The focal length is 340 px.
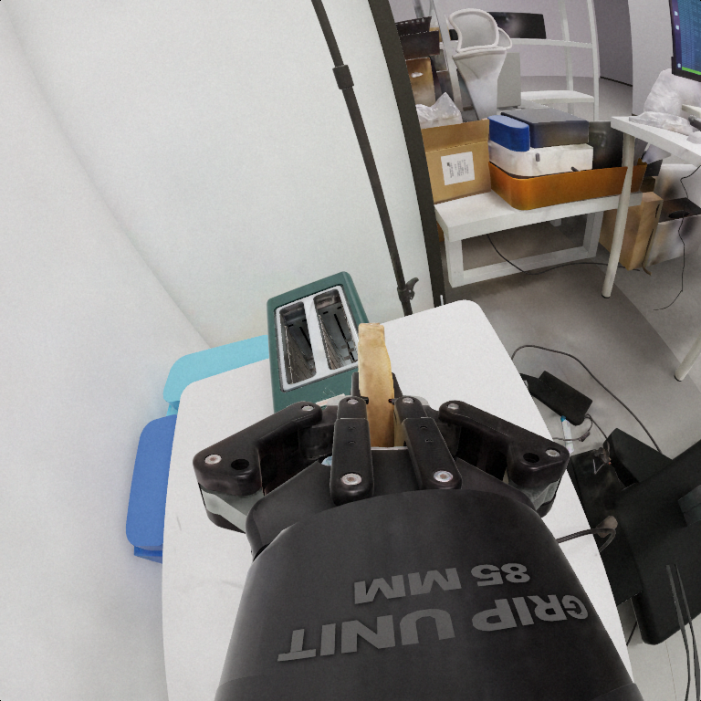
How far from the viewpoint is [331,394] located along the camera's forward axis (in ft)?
1.101

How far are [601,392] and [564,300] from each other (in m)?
0.435

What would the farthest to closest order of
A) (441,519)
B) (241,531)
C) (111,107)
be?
(111,107), (241,531), (441,519)

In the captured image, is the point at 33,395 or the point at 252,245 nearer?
the point at 33,395

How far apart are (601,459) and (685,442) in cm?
43.8

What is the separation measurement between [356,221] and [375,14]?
541 mm

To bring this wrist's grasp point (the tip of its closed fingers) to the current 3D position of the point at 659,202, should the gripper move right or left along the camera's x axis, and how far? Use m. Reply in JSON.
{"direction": "right", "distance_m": 1.255}

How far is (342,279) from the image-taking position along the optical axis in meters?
0.452

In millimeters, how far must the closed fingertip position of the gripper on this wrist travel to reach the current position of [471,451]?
69

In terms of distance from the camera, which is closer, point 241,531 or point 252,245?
point 241,531

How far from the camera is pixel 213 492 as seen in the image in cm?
9.7

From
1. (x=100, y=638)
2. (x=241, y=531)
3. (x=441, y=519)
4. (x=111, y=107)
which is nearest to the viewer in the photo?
(x=441, y=519)

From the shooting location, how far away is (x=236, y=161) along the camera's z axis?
69.2 centimetres

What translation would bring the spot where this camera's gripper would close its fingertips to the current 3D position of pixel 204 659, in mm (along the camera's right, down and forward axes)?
(-212, 398, 109)

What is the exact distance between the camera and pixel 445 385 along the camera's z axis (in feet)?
1.615

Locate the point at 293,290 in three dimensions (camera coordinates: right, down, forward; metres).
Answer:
(-0.080, -0.083, 0.467)

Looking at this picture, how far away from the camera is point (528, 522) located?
1.95 inches

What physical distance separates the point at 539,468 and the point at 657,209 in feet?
5.223

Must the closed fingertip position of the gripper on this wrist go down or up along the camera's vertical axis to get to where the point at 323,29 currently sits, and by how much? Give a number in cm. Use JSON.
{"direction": "up", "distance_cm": 49.8}

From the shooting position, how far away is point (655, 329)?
0.952m

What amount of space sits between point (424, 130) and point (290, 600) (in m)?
1.043

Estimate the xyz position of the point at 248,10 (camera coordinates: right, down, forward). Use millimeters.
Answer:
(-211, -704, 431)

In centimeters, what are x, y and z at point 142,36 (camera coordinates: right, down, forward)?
(-44.8, -67.8, 40.9)

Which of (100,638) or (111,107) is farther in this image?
(111,107)

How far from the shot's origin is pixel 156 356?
802 millimetres

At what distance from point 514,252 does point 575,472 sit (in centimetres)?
108.7

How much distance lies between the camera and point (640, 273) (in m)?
1.137
